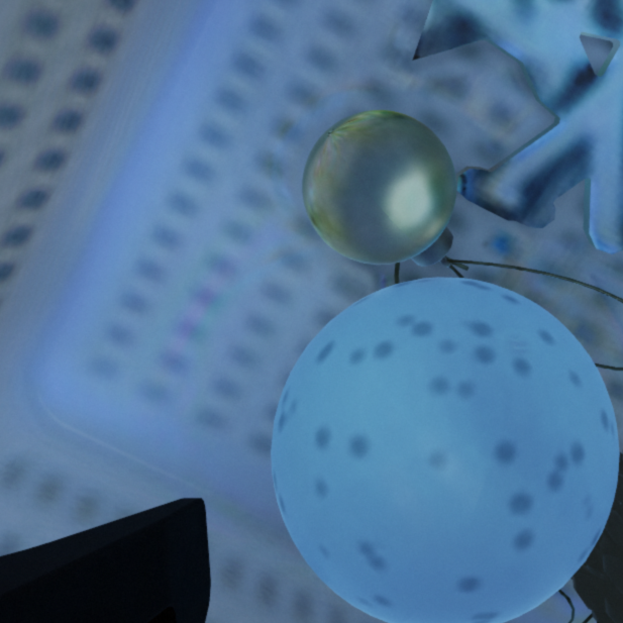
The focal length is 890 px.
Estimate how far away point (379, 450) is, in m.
0.126
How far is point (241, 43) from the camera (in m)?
0.167
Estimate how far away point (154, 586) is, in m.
0.092
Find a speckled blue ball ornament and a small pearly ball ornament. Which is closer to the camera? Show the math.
Speckled blue ball ornament: at (393, 451), depth: about 12.5 cm
Small pearly ball ornament: at (375, 185), depth: about 14.6 cm
Comparison: 12.5 < 14.6
Closer to the camera: speckled blue ball ornament
